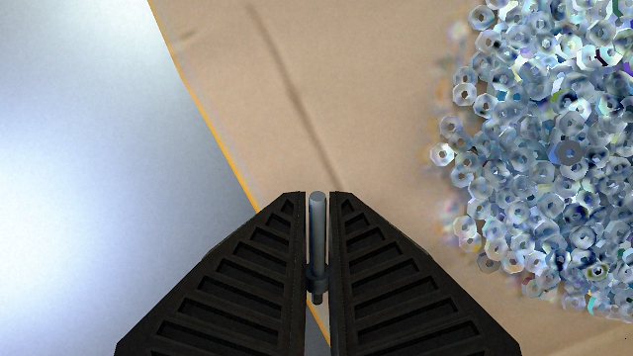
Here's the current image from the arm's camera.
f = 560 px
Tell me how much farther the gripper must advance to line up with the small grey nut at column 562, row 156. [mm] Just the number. 30
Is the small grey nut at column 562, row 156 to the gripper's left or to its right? right
